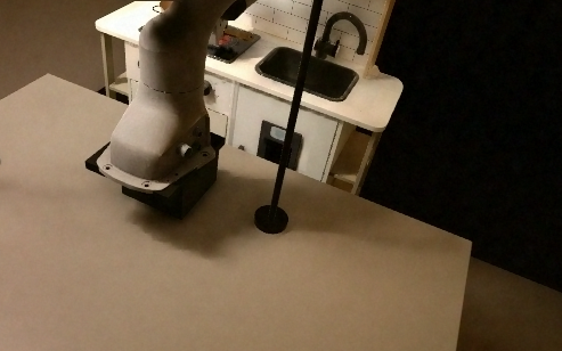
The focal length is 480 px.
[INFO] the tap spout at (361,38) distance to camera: 1.21 m.
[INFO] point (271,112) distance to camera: 1.20 m.
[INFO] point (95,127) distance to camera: 1.12 m.
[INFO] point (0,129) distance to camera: 1.07 m.
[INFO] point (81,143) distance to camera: 1.08 m.
